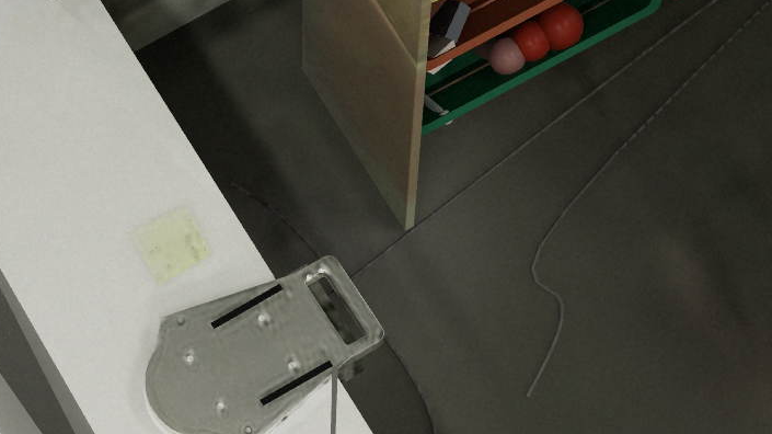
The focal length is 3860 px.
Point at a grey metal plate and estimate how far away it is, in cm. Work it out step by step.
Position in the image: (249, 381)
Edges: (155, 418), (354, 286)
Span in the image = sqrt((354 - 155)^2 + (418 - 286)^2) = 239 px
Real span: about 28.4 cm
Depth = focal length * real span / span in the image = 3860 * 28.4 / 239 = 458.7 cm
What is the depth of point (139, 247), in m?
4.57
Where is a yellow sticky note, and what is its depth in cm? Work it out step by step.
Position in the image: (176, 240)
Edges: (144, 258), (199, 230)
Span in the image = sqrt((199 - 144)^2 + (258 - 230)^2) = 62 px
Real span: about 7.4 cm
Depth = focal length * real span / span in the image = 3860 * 7.4 / 62 = 460.7 cm
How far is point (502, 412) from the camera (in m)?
5.27
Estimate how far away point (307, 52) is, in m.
5.38
